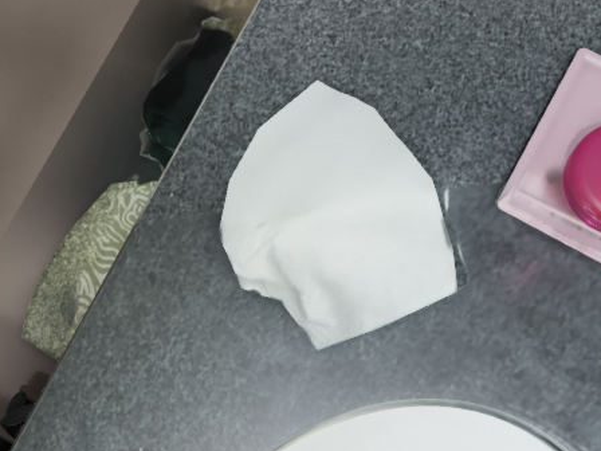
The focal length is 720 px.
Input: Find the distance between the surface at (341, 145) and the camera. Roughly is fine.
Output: From the viewpoint of this photo, the surface at (341, 145) is 50 cm away.
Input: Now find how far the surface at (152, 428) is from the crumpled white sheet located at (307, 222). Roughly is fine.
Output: The crumpled white sheet located at (307, 222) and the surface at (152, 428) sit about 17 cm from each other.
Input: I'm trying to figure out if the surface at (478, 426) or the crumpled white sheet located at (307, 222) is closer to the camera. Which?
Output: Out of the surface at (478, 426) and the crumpled white sheet located at (307, 222), closest to the camera is the crumpled white sheet located at (307, 222).
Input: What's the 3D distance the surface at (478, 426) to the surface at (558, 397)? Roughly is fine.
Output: The Euclidean distance from the surface at (478, 426) to the surface at (558, 397) measures 13 cm.
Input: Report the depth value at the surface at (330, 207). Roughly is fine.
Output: From the viewpoint of this photo, the surface at (330, 207) is 49 cm away.
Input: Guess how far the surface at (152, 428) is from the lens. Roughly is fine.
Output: Measured from the camera, the surface at (152, 428) is 47 cm away.
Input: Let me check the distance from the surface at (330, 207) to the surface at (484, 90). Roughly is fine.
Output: The segment joining the surface at (330, 207) and the surface at (484, 90) has a length of 14 cm.
